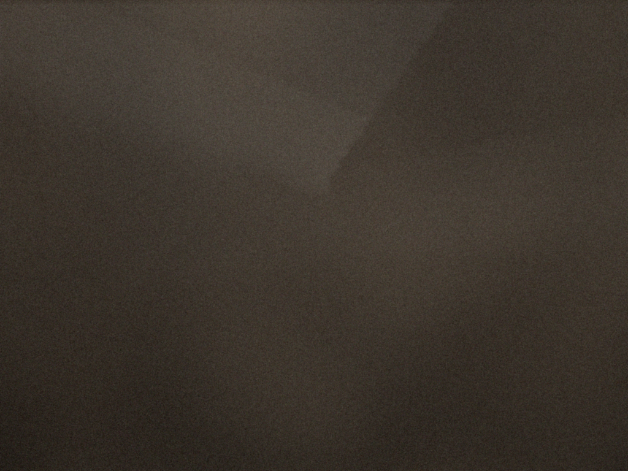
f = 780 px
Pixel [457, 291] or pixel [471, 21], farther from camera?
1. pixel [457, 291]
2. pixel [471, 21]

1

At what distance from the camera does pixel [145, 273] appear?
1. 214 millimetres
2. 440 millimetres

2

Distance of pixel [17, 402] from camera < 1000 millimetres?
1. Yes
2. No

1

